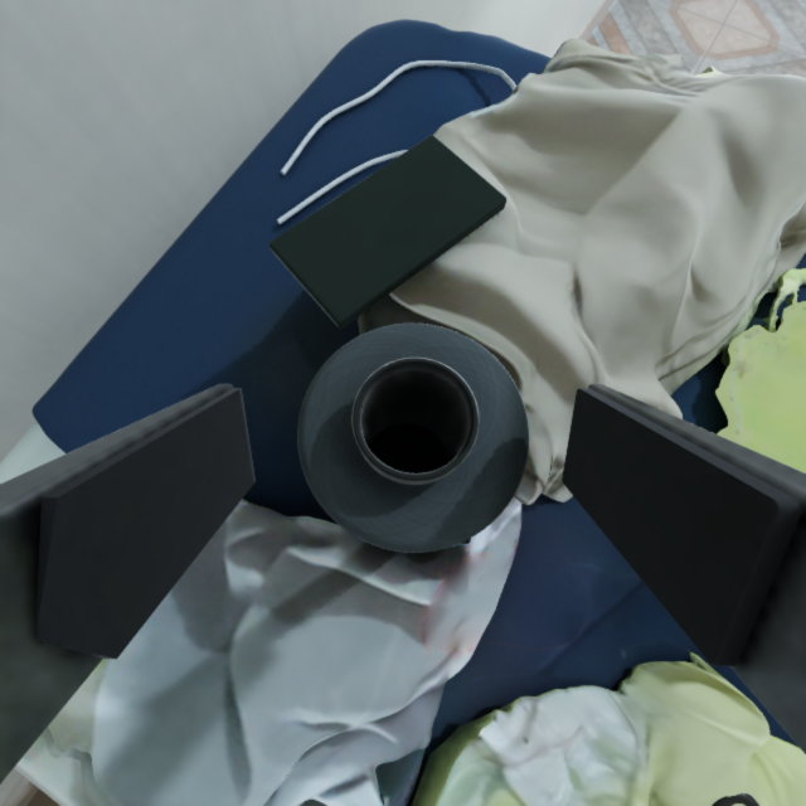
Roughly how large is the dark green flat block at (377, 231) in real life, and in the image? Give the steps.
Actual size: about 11.4 cm
Opposite edges: (303, 287), (468, 165)
Apparent size = sqrt((468 - 303)^2 + (287 - 165)^2) = 205 px
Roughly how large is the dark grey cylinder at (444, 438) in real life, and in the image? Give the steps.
Actual size: about 6.9 cm
Opposite edges: (297, 438), (528, 438)
Apparent size = 528 - 297 = 231 px
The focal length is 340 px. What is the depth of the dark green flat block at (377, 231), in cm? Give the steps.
Distance from the camera = focal length * actual size / apparent size = 340 * 11.4 / 205 = 18.9 cm
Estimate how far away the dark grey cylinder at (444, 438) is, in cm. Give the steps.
Distance from the camera = focal length * actual size / apparent size = 340 * 6.9 / 231 = 10.2 cm
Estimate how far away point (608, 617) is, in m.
0.22
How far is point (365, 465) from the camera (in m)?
0.10
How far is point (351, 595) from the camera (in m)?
0.18
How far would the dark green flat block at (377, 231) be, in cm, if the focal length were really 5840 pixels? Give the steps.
Distance from the camera = focal length * actual size / apparent size = 5840 * 11.4 / 205 = 324.8 cm
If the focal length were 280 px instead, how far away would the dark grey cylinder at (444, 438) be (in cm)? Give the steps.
Distance from the camera = focal length * actual size / apparent size = 280 * 6.9 / 231 = 8.4 cm
